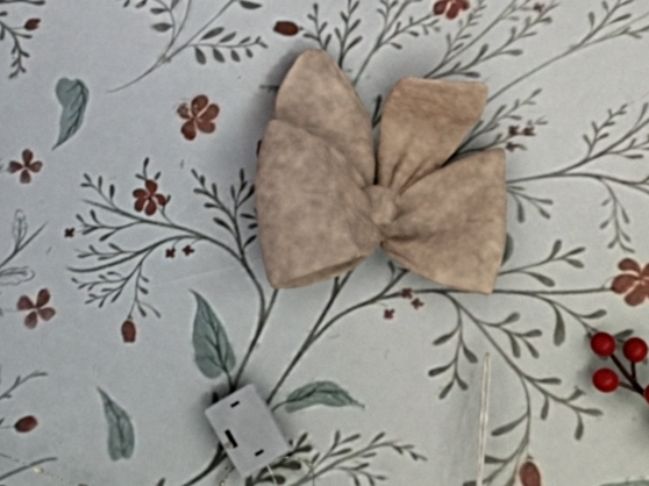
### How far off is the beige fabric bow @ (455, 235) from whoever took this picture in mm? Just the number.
374

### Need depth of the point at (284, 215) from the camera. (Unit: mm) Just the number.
355

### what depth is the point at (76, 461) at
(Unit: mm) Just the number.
385

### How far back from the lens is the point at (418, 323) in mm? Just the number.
392

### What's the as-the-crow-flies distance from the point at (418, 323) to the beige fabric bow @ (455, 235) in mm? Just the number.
37

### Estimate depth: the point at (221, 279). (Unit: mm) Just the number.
396

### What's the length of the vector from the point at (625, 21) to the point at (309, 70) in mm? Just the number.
118

